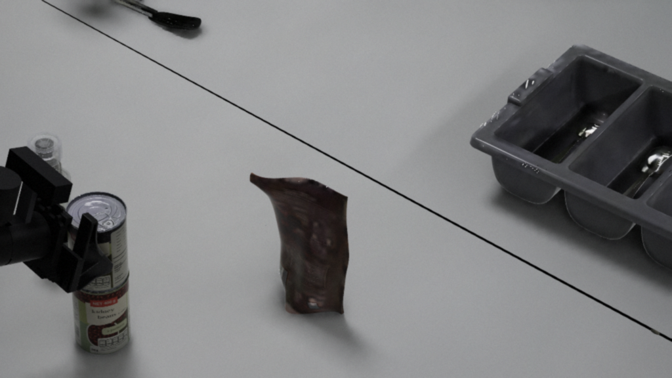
How much distance lies between the grey cutlery tray at (571, 87) and the brown pouch at (305, 282), point to point (meters)? A rough figure will do.
0.6
Compute the depth of point (601, 158) in camera coordinates. [meters] A rough figure will do.
2.4
What depth would a depth sensor at the camera report for the brown pouch at (305, 282) (meters)? A rough figure will do.
2.2
Report the depth value at the grey cutlery tray at (571, 87). [meters] A rough figure will do.
2.5
